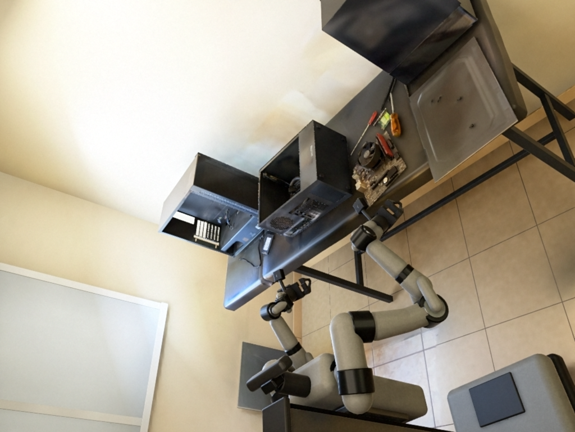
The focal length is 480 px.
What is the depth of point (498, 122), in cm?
142.3
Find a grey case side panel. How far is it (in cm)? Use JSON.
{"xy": [488, 113], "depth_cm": 146.3}
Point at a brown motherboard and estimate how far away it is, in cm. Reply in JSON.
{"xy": [387, 165], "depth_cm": 179.9}
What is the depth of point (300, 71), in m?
2.117
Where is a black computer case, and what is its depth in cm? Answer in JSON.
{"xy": [314, 158], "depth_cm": 191.1}
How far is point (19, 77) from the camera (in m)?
2.163
